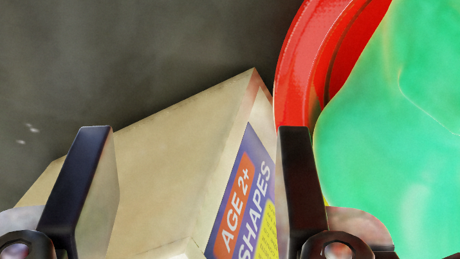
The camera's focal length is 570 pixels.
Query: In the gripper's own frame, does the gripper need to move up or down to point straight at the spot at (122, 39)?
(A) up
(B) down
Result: B
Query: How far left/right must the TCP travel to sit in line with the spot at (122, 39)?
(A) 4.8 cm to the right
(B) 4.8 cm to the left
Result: B
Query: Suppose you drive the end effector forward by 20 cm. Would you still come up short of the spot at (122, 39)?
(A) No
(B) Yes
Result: A
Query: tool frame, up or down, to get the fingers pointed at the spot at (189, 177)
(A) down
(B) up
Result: A
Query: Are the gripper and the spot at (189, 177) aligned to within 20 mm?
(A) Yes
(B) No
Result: B
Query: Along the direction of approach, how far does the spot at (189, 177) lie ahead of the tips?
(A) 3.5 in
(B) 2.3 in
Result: B
